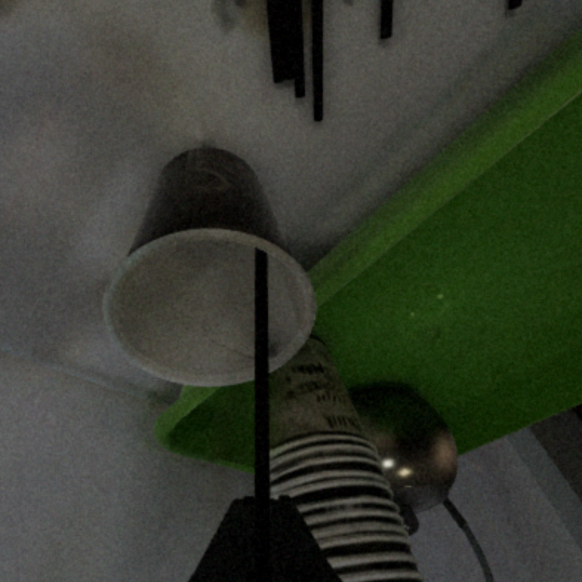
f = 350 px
To aim directly at the paper cup at (x=206, y=252), the end effector must shift, in its own camera frame, up.
Pointing the TCP at the black straw at (x=387, y=0) means moving it in the image up.
In this image, the paper cup at (x=206, y=252) sits on the gripper's left.
Measured against the claw, the black straw at (x=387, y=0) lies right.
The along-axis distance from the fingertips to the paper cup at (x=206, y=252) works out to 12.6 centimetres.
The gripper's remaining advance to be level with the black straw at (x=387, y=0) is 9.0 centimetres.
